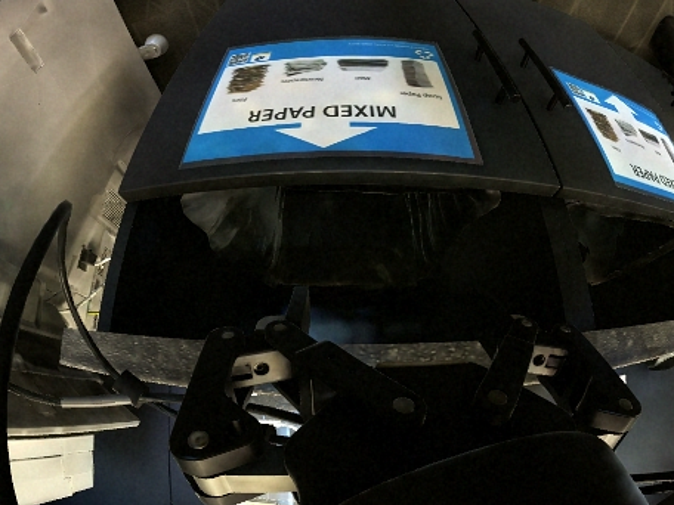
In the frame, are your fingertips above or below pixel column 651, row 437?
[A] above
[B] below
A
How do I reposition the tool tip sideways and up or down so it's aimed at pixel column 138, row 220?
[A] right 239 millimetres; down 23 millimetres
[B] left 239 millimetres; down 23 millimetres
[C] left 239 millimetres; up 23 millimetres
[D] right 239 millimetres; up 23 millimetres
C
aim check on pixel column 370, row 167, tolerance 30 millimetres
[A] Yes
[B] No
B
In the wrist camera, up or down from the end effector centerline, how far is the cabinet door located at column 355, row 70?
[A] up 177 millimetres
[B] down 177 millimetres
A
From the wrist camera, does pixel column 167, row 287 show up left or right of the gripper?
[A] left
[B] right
A
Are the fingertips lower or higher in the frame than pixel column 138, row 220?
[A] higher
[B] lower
B
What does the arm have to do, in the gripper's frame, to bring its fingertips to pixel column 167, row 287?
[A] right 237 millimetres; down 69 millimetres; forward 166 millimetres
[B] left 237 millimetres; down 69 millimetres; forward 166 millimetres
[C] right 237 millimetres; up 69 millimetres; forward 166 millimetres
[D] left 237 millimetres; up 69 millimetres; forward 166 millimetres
B
